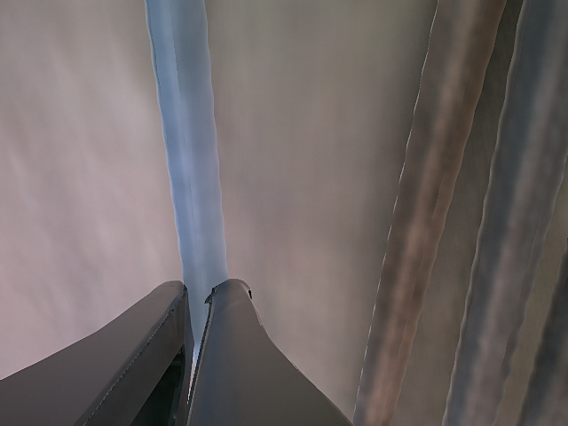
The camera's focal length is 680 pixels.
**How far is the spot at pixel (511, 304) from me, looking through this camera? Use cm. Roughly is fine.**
9 cm

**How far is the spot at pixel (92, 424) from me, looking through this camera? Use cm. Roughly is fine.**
7 cm

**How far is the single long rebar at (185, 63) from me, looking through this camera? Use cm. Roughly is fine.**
10 cm

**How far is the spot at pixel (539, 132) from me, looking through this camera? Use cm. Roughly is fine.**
8 cm

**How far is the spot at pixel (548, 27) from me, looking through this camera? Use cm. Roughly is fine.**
7 cm

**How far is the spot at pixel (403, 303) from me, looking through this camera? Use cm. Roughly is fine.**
11 cm

